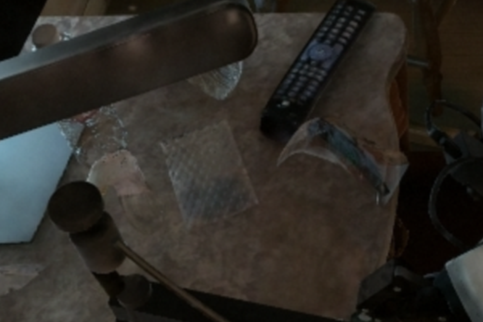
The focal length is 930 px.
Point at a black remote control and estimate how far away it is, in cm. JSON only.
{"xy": [314, 76], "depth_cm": 104.2}
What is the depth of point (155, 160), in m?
1.070
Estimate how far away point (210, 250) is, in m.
0.987
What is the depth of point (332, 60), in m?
1.051
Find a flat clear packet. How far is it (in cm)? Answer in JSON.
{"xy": [224, 189], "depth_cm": 101.2}
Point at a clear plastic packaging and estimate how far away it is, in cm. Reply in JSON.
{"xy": [142, 203], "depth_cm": 101.8}
